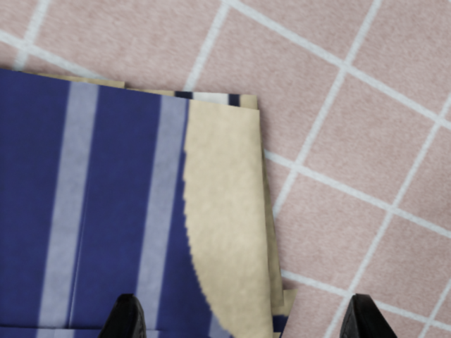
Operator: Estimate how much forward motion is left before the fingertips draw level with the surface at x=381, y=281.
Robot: 5.3cm
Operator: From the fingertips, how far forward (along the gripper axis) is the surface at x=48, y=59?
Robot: 5.0cm
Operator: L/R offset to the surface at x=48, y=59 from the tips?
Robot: 5.5cm left
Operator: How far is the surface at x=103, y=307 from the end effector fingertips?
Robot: 4.7cm
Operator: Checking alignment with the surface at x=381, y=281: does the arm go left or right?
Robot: right
